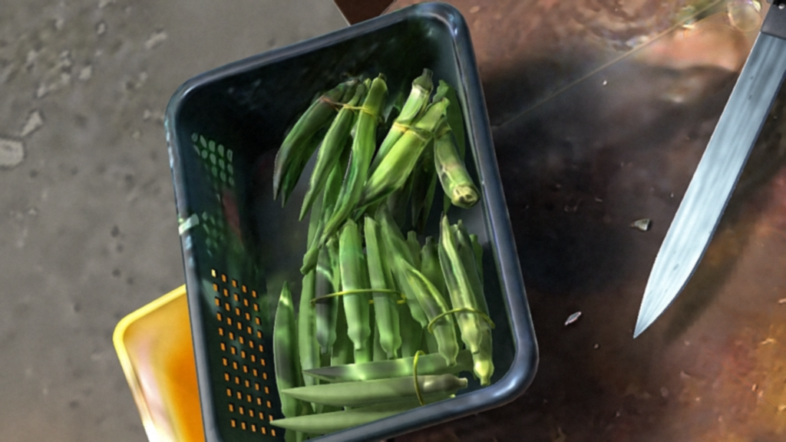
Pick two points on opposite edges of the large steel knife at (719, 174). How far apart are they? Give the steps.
Physical size ≈ 3.4 cm
Endpoints: (698, 164), (737, 182)
Size in the image = √((737 - 698)² + (182 - 164)²) = 43 px
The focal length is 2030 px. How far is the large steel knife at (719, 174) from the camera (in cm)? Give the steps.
Distance = focal length × physical size / size in the image = 2030 × 3.4 / 43 = 160.5 cm
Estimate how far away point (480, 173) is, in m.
1.550
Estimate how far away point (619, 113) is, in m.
1.634
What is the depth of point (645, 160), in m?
1.609
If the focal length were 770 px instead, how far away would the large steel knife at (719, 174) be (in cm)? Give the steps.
Distance = focal length × physical size / size in the image = 770 × 3.4 / 43 = 60.9 cm
